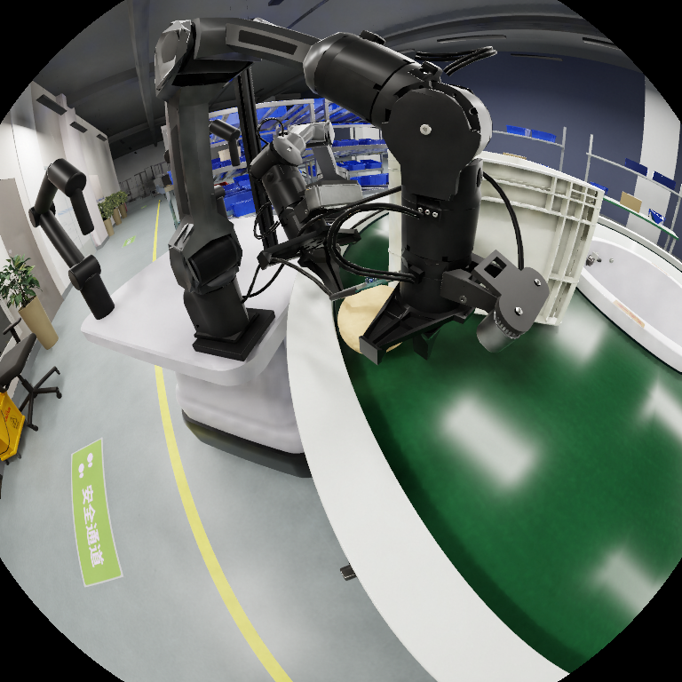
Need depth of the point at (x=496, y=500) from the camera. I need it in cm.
19.6 cm
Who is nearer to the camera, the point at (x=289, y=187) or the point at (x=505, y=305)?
The point at (x=505, y=305)
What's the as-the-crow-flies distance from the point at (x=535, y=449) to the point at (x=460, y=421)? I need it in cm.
9.2 cm
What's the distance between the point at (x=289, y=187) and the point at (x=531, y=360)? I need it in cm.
40.0 cm
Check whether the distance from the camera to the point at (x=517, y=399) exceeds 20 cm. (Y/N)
Y
